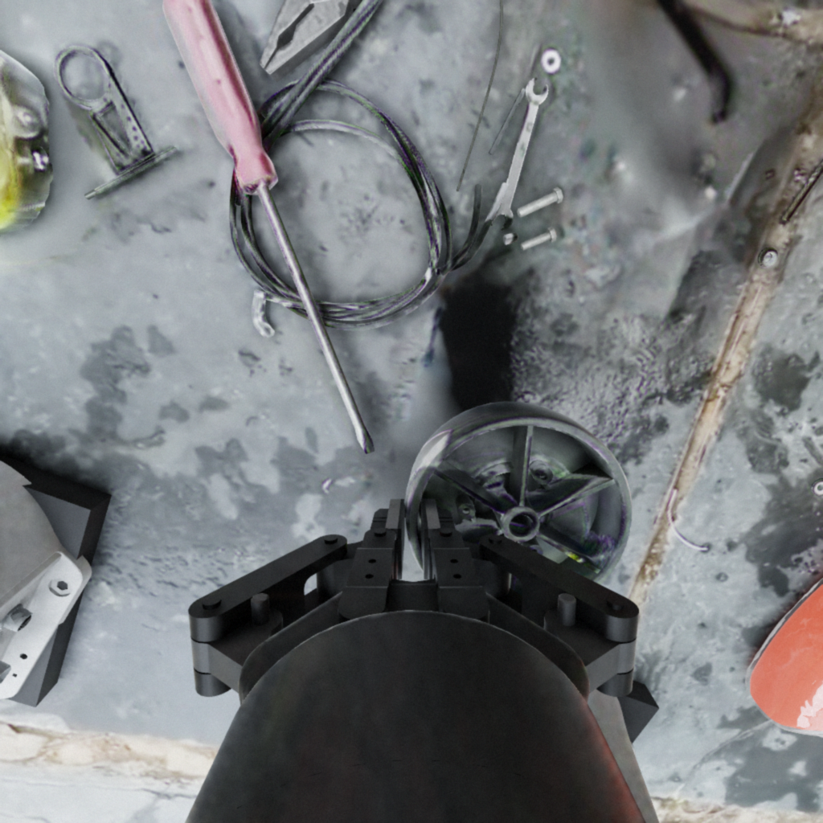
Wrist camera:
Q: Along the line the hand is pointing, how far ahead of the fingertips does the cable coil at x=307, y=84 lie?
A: 9.4 cm
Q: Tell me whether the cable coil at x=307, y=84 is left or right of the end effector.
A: left
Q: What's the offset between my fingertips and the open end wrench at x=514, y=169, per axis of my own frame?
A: 6.6 cm right, 19.5 cm up, 11.0 cm forward
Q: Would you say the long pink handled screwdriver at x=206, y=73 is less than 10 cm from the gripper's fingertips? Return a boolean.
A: false
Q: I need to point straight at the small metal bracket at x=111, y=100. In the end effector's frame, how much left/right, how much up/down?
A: 18.5 cm left, 23.1 cm up
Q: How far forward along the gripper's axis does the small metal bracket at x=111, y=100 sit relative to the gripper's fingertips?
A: 10.1 cm
